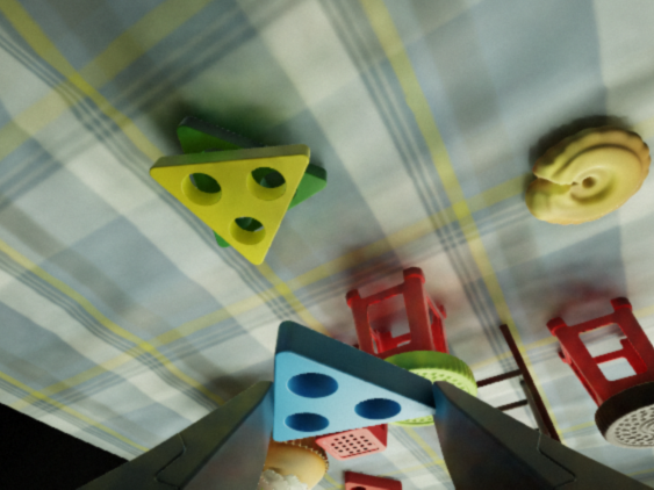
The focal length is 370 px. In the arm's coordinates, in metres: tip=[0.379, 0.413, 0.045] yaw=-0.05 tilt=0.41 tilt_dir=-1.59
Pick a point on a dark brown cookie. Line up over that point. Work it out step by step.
Dark brown cookie: at (652, 413)
Going straight down, the gripper lands at: (349, 245)
Offset right in the picture ≈ 0.122 m
Offset up in the picture ≈ -0.047 m
Picture right, in the arm's axes = (cos(yaw), sin(yaw)) = (cos(-0.05), sin(-0.05)) = (0.999, -0.050)
Picture up, in the arm's axes = (-sin(yaw), cos(yaw)) = (0.050, 0.999)
Move = offset right * picture right + offset up * picture up = 0.122 * (0.999, -0.050) + (-0.047) * (0.050, 0.999) = (0.120, -0.053) m
Goal = tip + move = (0.379, 0.413) + (0.120, -0.053) = (0.499, 0.360) m
Distance to move = sqrt(0.120^2 + (-0.053)^2) = 0.131 m
Lined up before moving (within 0.02 m)? 0.131 >= 0.02, so no
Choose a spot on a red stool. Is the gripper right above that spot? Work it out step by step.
Red stool: at (412, 290)
Going straight down, the gripper lands at: (349, 245)
Offset right in the picture ≈ 0.027 m
Offset up in the picture ≈ -0.014 m
Picture right, in the arm's axes = (cos(yaw), sin(yaw)) = (cos(-0.05), sin(-0.05)) = (0.999, -0.050)
Picture up, in the arm's axes = (-sin(yaw), cos(yaw)) = (0.050, 0.999)
Move = offset right * picture right + offset up * picture up = 0.027 * (0.999, -0.050) + (-0.014) * (0.050, 0.999) = (0.026, -0.015) m
Goal = tip + move = (0.379, 0.413) + (0.026, -0.015) = (0.405, 0.398) m
Distance to move = sqrt(0.026^2 + (-0.015)^2) = 0.030 m
Lined up (within 0.02 m)? 0.030 >= 0.02, so no
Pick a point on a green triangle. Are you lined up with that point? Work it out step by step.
Green triangle: at (194, 130)
Going straight down, the gripper lands at: (349, 245)
Offset right in the picture ≈ -0.052 m
Offset up in the picture ≈ 0.057 m
Picture right, in the arm's axes = (cos(yaw), sin(yaw)) = (cos(-0.05), sin(-0.05)) = (0.999, -0.050)
Picture up, in the arm's axes = (-sin(yaw), cos(yaw)) = (0.050, 0.999)
Move = offset right * picture right + offset up * picture up = -0.052 * (0.999, -0.050) + 0.057 * (0.050, 0.999) = (-0.049, 0.060) m
Goal = tip + move = (0.379, 0.413) + (-0.049, 0.060) = (0.330, 0.473) m
Distance to move = sqrt((-0.049)^2 + 0.060^2) = 0.077 m
Lined up (within 0.02 m)? 0.077 >= 0.02, so no
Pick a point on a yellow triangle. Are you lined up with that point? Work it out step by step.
Yellow triangle: at (270, 202)
Going straight down, the gripper lands at: (349, 245)
Offset right in the picture ≈ -0.029 m
Offset up in the picture ≈ 0.035 m
Picture right, in the arm's axes = (cos(yaw), sin(yaw)) = (cos(-0.05), sin(-0.05)) = (0.999, -0.050)
Picture up, in the arm's axes = (-sin(yaw), cos(yaw)) = (0.050, 0.999)
Move = offset right * picture right + offset up * picture up = -0.029 * (0.999, -0.050) + 0.035 * (0.050, 0.999) = (-0.027, 0.036) m
Goal = tip + move = (0.379, 0.413) + (-0.027, 0.036) = (0.352, 0.449) m
Distance to move = sqrt((-0.027)^2 + 0.036^2) = 0.045 m
Lined up (within 0.02 m)? 0.045 >= 0.02, so no
